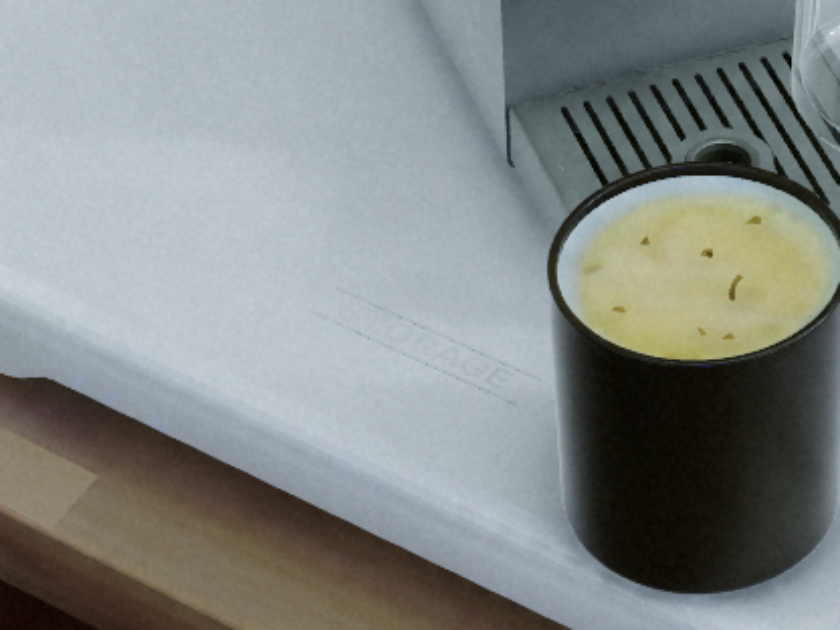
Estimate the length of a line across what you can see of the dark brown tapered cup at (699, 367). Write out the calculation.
Actual size ≈ 12.8 cm
Opposite edges: (699, 161), (699, 595)
Apparent size = 595 - 161 = 434 px
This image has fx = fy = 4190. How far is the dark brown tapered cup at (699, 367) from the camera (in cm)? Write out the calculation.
Depth = focal length · actual size / apparent size = 4190 · 12.8 / 434 = 123.6 cm
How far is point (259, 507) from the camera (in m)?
1.33
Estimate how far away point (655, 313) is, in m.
1.20
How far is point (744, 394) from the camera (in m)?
1.18
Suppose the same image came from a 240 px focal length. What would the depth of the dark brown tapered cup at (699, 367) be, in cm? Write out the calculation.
Depth = focal length · actual size / apparent size = 240 · 12.8 / 434 = 7.1 cm
